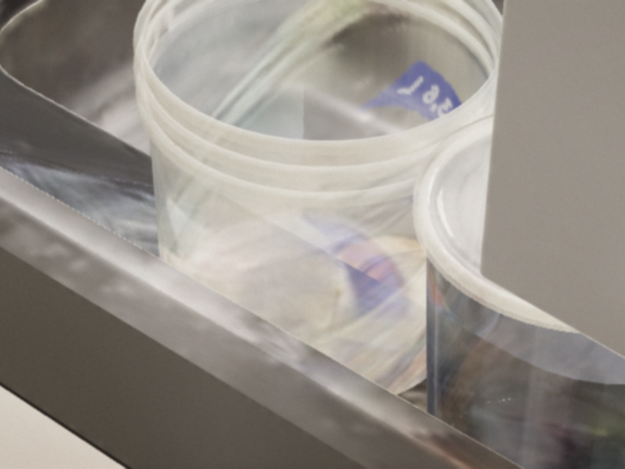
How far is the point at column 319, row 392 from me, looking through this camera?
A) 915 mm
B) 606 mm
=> A
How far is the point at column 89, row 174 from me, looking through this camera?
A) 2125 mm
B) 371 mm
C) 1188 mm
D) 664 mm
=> C
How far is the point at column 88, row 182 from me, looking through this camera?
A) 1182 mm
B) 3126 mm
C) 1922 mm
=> A
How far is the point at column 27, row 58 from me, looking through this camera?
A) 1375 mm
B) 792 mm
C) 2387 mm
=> A
